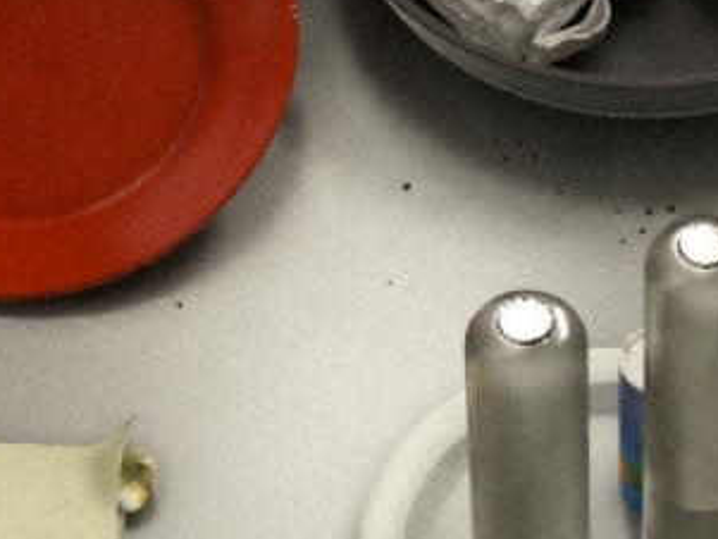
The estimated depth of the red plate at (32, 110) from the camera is 221 cm.
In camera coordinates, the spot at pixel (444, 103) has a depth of 223 cm.
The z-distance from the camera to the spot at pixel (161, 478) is 209 cm.
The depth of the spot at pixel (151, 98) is 221 cm.
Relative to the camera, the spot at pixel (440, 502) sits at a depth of 207 cm.
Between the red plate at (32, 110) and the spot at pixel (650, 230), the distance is 30 cm.
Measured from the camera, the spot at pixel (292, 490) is 209 cm away.
